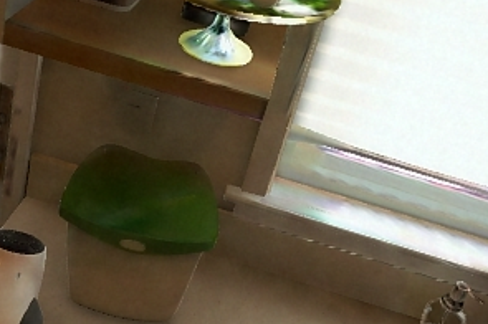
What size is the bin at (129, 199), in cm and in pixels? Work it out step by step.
Physical span ≈ 28.3 cm
Edge pixels: (116, 317), (152, 158)
Span in pixels = sqrt((152 - 116)^2 + (317 - 158)^2) = 163 px
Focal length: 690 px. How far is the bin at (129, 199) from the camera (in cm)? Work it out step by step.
Depth = focal length * physical span / span in pixels = 690 * 28.3 / 163 = 119.8 cm
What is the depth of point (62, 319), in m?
1.19
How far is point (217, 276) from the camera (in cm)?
137.1
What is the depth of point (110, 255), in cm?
114.3
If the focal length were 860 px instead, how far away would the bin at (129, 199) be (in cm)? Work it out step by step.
Depth = focal length * physical span / span in pixels = 860 * 28.3 / 163 = 149.3 cm
